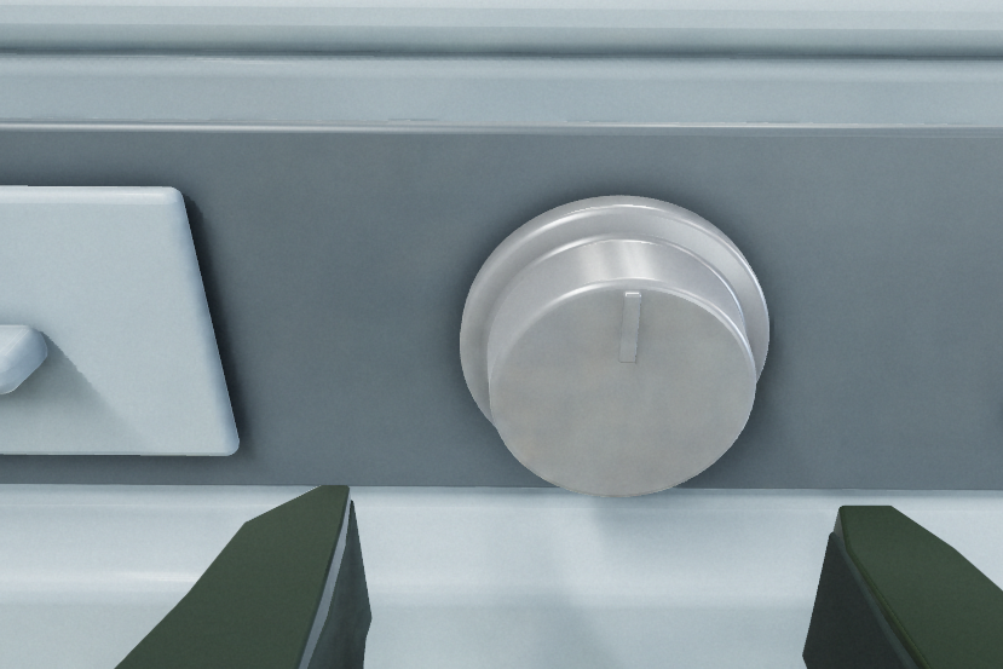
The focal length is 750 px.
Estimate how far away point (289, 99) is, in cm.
10.9
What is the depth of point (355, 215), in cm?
11.5
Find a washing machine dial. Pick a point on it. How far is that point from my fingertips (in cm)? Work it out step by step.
Where the fingertips would meet: at (583, 541), depth: about 9.1 cm
Washing machine dial: at (668, 365), depth: about 10.6 cm
Ahead = object depth - fingertip depth = 10.6 - 9.1 = 1.5 cm
Right of the fingertips: about 1.3 cm
Down from the fingertips: about -2.0 cm
Total distance = sqrt(ahead^2 + right^2 + down^2) = sqrt(1.5^2 + 1.3^2 + (-2.0)^2) = 2.8 cm
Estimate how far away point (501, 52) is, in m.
0.108
